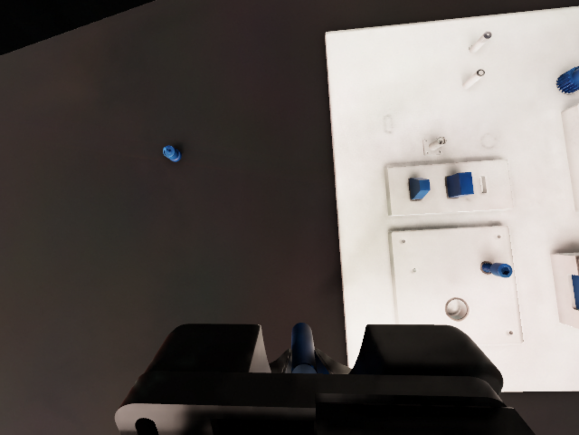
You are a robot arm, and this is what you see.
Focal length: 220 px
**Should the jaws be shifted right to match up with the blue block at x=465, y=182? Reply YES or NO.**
YES

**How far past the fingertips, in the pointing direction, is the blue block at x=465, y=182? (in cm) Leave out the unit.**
10.5

